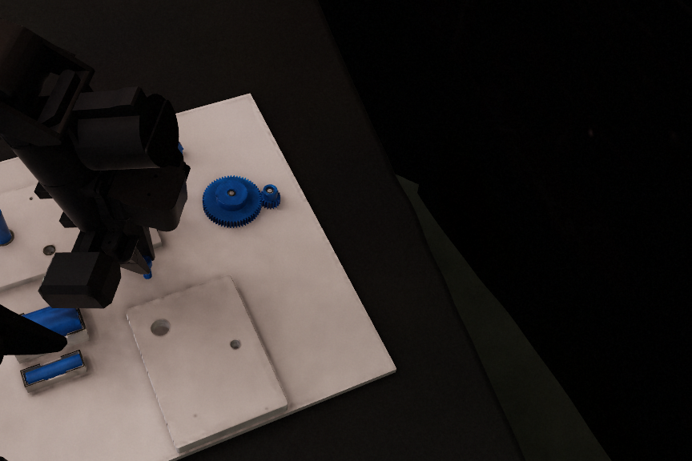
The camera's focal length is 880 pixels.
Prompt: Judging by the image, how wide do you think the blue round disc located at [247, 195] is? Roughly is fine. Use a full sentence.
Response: The blue round disc located at [247, 195] is roughly 6 cm across.

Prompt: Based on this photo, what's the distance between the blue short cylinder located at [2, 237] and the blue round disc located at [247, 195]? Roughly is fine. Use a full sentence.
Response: The 3D distance between the blue short cylinder located at [2, 237] and the blue round disc located at [247, 195] comes to 24 cm.

